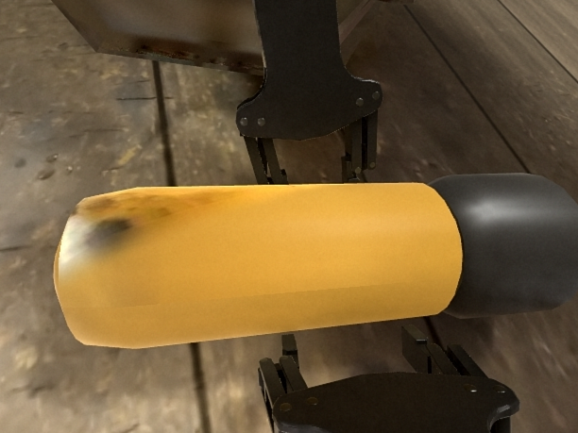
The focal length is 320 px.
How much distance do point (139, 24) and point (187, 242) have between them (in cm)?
28.8

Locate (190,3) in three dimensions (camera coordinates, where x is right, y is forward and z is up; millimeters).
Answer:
(-86, 282, 187)

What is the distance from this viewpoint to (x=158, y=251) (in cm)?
13.5

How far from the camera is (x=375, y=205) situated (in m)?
0.162

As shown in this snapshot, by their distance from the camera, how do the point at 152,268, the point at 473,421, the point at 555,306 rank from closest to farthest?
the point at 473,421, the point at 152,268, the point at 555,306

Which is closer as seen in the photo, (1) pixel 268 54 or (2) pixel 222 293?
(2) pixel 222 293

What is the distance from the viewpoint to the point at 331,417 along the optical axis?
4.31 inches

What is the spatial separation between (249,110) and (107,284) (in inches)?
4.65

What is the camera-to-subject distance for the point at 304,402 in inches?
4.66

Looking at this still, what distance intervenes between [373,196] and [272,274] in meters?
0.067

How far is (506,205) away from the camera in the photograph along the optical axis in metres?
0.167

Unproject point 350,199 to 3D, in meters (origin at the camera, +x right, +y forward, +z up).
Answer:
(0.031, 0.163, 0.009)

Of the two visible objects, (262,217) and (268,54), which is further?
(268,54)

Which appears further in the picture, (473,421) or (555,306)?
(555,306)

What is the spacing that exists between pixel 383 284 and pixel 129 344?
0.399ft

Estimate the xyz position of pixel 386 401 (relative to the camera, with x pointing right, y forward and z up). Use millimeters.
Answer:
(35, 117, -67)

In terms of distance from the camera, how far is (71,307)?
0.132 meters

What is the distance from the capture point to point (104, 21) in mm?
308

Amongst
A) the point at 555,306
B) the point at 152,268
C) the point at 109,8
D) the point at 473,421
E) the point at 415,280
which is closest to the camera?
the point at 473,421

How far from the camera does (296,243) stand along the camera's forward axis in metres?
0.145

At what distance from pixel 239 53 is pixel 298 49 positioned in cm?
17.3

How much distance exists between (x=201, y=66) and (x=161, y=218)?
229 mm

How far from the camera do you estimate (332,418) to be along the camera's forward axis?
0.109 meters
